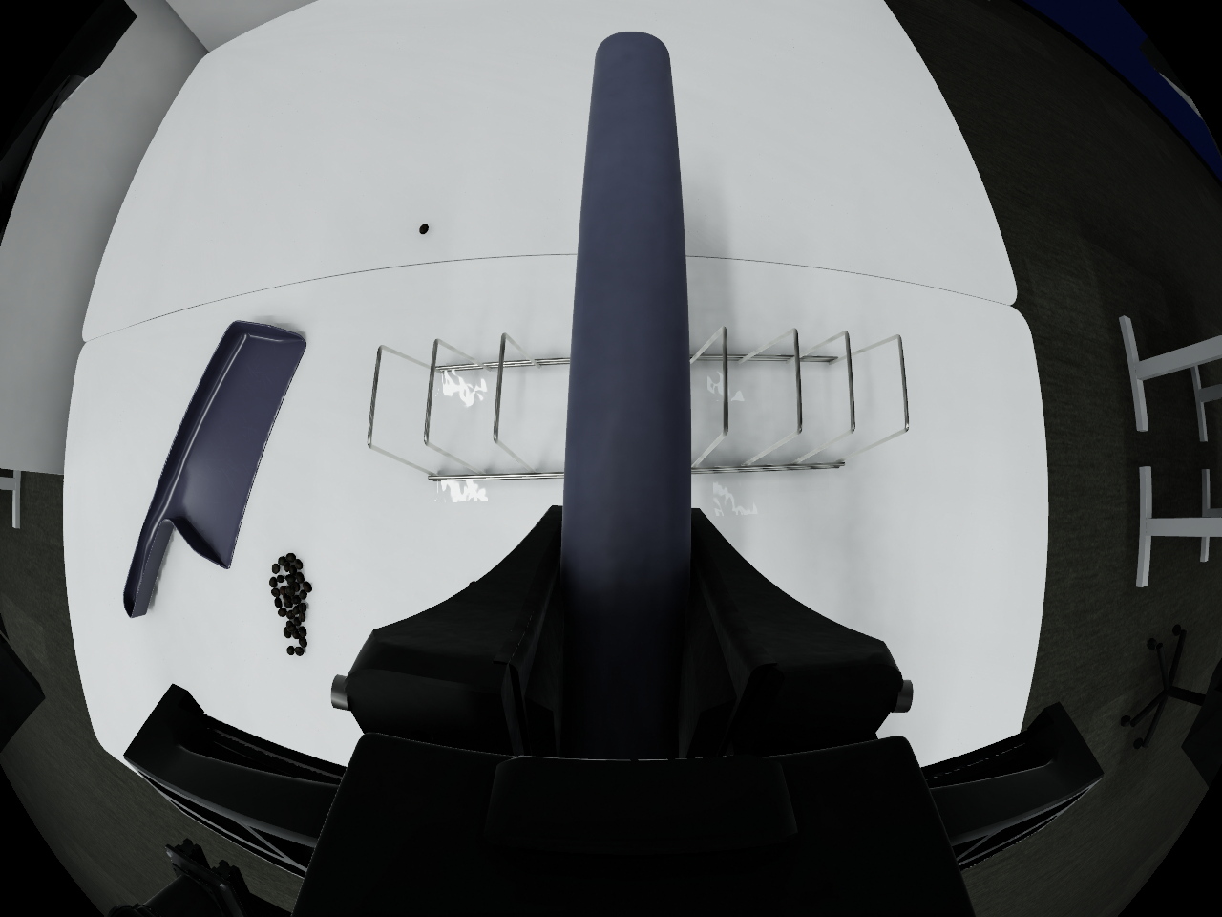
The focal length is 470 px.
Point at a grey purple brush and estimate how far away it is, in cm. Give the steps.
Position in the image: (617, 319)
Edge pixels: (568, 394), (691, 397)
Size in pixels = √((691 − 568)² + (397 − 394)²) = 123 px
Physical size ≈ 2.5 cm
Distance = focal length × physical size / size in pixels = 470 × 2.5 / 123 = 9.6 cm
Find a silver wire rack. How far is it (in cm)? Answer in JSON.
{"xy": [692, 358], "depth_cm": 31.6}
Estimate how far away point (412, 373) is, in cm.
33.5
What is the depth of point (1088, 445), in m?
1.065
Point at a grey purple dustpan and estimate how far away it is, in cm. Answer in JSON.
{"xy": [205, 450], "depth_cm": 32.8}
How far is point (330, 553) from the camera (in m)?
0.323
